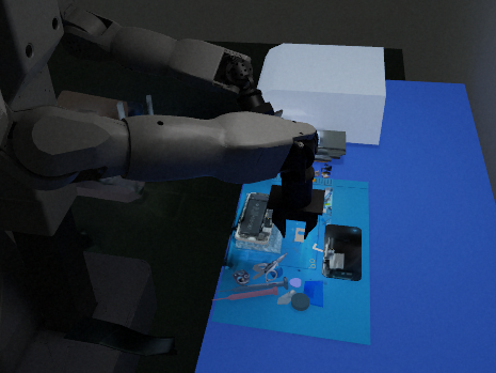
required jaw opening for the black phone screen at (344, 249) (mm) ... 75
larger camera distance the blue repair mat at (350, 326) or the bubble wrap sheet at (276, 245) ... bubble wrap sheet
